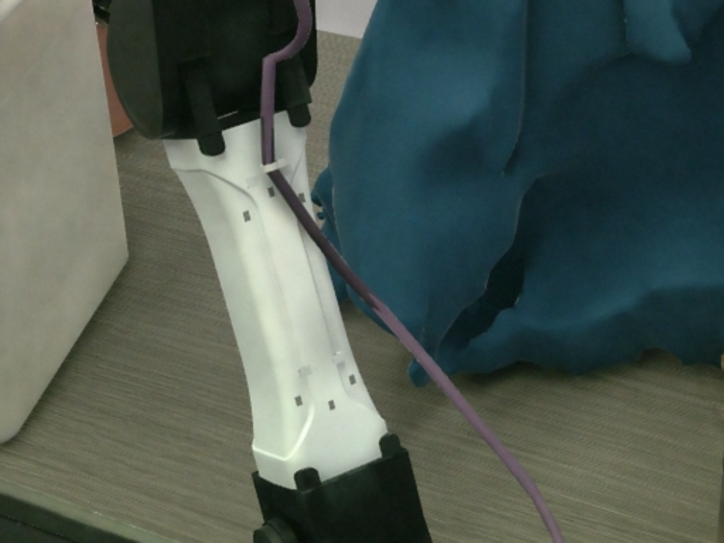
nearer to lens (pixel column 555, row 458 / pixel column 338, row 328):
Pixel column 338, row 328
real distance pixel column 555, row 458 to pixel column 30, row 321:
0.38 metres
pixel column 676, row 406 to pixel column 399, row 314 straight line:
0.25 metres
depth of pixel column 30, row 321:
1.28 metres
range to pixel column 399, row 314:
1.15 metres
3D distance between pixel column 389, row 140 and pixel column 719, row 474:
0.33 metres
